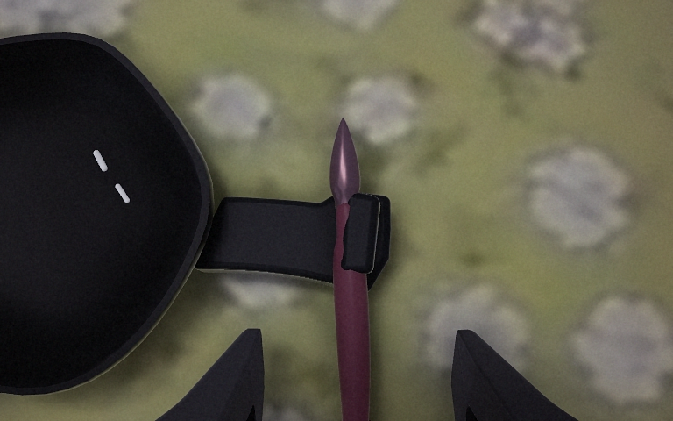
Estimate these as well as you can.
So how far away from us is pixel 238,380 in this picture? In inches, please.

Around 4.1 inches.

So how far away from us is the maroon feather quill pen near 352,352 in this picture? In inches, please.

Around 5.1 inches.

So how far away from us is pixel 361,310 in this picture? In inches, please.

Around 5.2 inches.

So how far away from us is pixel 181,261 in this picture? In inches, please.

Around 5.3 inches.

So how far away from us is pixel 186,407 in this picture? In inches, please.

Around 3.7 inches.

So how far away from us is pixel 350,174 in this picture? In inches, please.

Around 5.3 inches.

